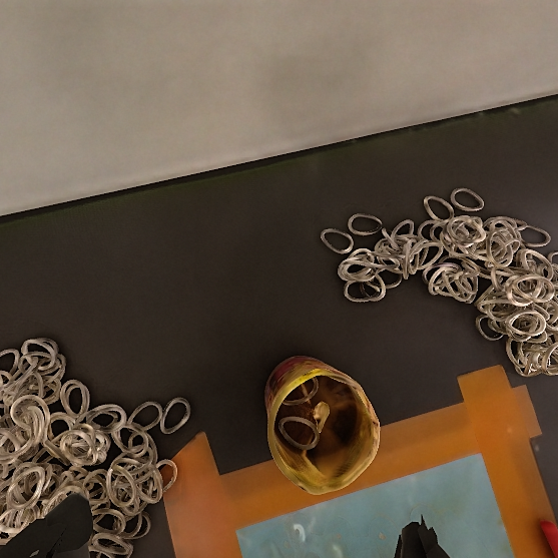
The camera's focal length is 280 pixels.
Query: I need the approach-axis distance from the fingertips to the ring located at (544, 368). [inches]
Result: It's 4.2 inches.
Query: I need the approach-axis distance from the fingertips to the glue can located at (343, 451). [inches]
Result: It's 2.9 inches.
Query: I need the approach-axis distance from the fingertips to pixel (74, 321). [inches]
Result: It's 5.4 inches.
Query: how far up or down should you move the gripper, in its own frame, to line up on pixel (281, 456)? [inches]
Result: The TCP, moving up or down in the gripper's frame to center on pixel (281, 456), needs to go 1.0 inches down.
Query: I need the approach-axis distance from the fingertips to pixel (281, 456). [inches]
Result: It's 2.1 inches.
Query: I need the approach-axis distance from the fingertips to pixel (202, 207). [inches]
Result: It's 6.8 inches.
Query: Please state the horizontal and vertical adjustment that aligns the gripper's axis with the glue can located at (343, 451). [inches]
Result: The alignment correction needed for the glue can located at (343, 451) in gripper coordinates is 2.4 inches to the right and 1.6 inches down.
